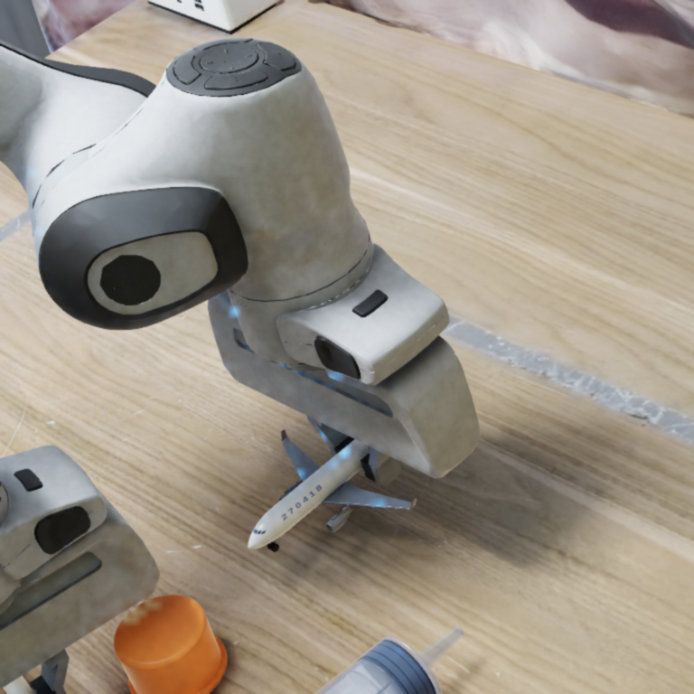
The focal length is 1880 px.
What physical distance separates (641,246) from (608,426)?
18.5cm

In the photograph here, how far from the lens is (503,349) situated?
1.27 meters

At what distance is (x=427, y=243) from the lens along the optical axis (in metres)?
1.39

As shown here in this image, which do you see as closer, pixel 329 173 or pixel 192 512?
pixel 329 173

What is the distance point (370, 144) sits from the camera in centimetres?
151.4

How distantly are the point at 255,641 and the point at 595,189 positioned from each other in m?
0.46

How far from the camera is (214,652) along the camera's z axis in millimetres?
1099

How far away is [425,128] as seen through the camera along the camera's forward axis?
151.0 cm

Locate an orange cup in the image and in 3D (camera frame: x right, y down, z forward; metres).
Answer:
(174, 658), at (-0.098, 0.177, 1.072)

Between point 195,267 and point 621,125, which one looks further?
point 621,125

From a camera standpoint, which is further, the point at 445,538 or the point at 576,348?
the point at 576,348

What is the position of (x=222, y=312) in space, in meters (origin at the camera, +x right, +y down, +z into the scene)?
(-0.076, -0.021, 1.152)

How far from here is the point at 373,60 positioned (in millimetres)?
1615

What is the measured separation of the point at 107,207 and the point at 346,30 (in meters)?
0.72

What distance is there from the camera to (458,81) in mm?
1552

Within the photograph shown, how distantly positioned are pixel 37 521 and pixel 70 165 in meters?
0.19

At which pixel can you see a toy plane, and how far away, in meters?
(327, 481), 1.143 meters

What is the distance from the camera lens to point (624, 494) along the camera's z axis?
3.718ft

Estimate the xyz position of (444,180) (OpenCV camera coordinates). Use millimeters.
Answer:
(75, -128, 1446)
